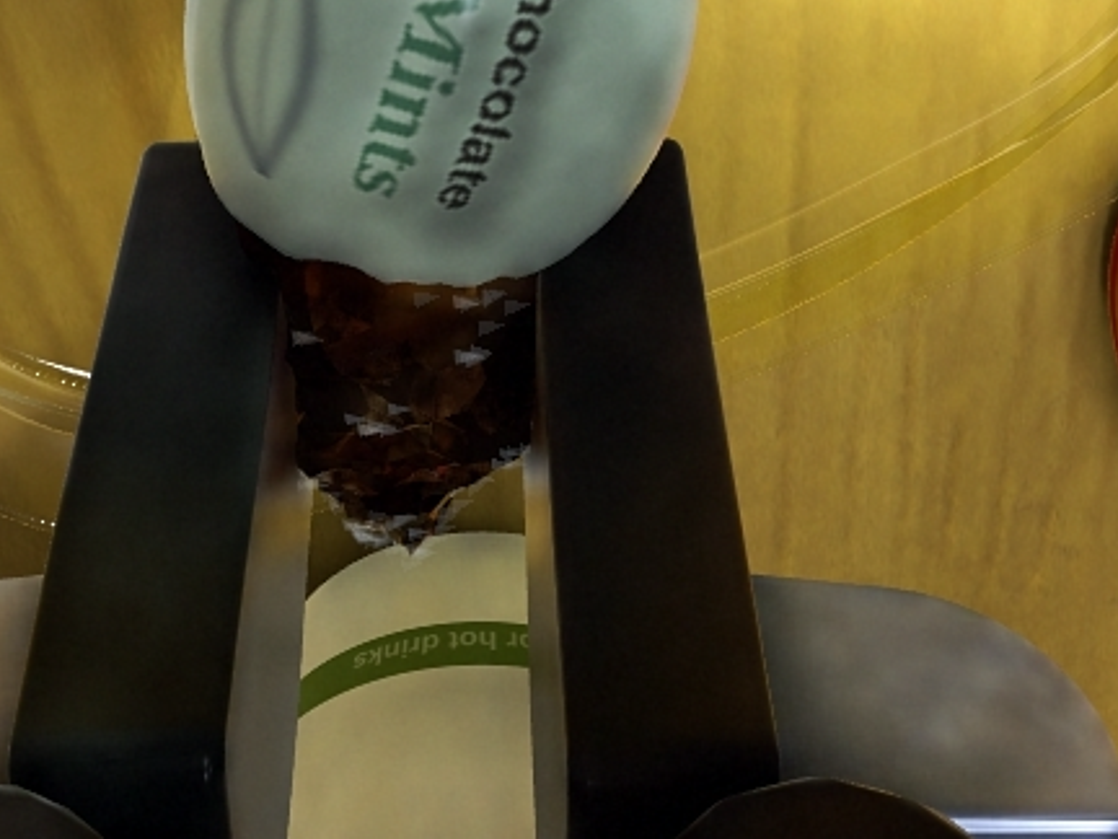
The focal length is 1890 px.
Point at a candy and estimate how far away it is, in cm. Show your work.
Position in the image: (487, 19)
Endpoints: (184, 27), (680, 98)
Size in pixels = √((680 - 184)² + (98 - 27)²) = 501 px
Physical size ≈ 1.9 cm
Depth = focal length × physical size / size in pixels = 1890 × 1.9 / 501 = 7.2 cm
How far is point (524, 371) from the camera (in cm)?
8.3
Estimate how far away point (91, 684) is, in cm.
6.3
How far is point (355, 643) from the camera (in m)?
0.250
